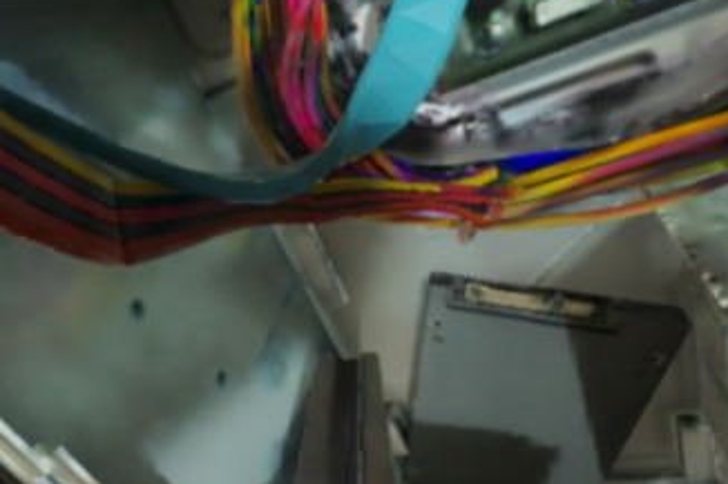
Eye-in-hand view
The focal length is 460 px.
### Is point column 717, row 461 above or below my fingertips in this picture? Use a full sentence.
Point column 717, row 461 appears below the fingertips in the picture.

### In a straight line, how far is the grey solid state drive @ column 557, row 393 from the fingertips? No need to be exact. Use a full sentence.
From the fingertips, the distance to the grey solid state drive @ column 557, row 393 comes to 3 inches.

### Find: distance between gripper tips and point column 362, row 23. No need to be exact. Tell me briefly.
Point column 362, row 23 sits 4 inches from the gripper's fingertips.

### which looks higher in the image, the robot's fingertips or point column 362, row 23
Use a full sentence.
In the image, point column 362, row 23 appears higher than the robot's fingertips.

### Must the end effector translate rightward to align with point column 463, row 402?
Yes

